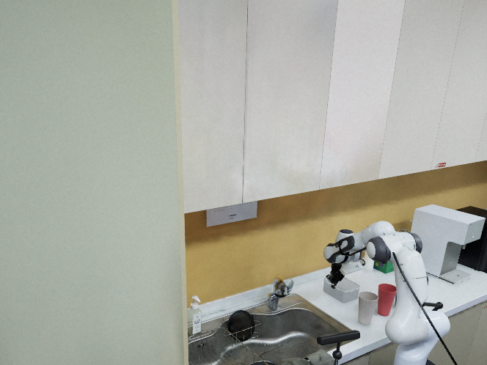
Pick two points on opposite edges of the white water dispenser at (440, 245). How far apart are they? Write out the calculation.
Physical size ≈ 42.0 cm
Endpoints: (433, 275), (450, 208)
Size in the image = √((450 − 433)² + (275 − 208)²) = 69 px
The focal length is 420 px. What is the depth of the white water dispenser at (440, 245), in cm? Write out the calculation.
Depth = focal length × physical size / size in the image = 420 × 42.0 / 69 = 255.7 cm
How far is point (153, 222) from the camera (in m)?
1.176
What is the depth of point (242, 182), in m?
1.642
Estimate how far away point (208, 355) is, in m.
2.077
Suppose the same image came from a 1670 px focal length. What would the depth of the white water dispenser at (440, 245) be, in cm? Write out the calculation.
Depth = focal length × physical size / size in the image = 1670 × 42.0 / 69 = 1016.5 cm
